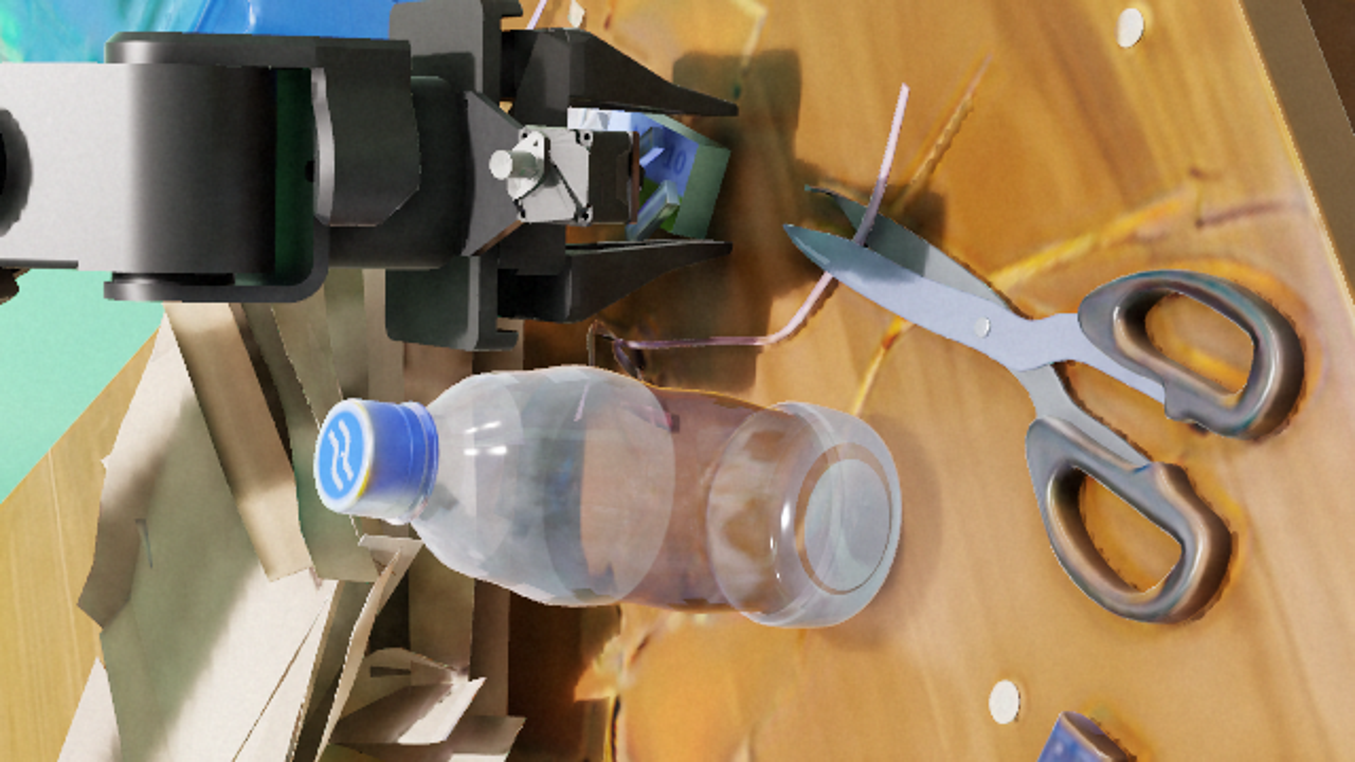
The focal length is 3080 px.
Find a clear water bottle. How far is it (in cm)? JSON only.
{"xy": [551, 492], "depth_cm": 80.2}
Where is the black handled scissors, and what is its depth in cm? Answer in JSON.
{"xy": [968, 320], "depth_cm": 85.2}
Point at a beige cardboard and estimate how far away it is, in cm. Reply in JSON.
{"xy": [320, 729], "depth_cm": 101.4}
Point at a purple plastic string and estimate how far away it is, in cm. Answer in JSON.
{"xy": [782, 335], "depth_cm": 92.4}
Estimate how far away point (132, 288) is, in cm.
85.5
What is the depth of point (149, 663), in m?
1.128
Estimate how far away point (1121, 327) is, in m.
0.800
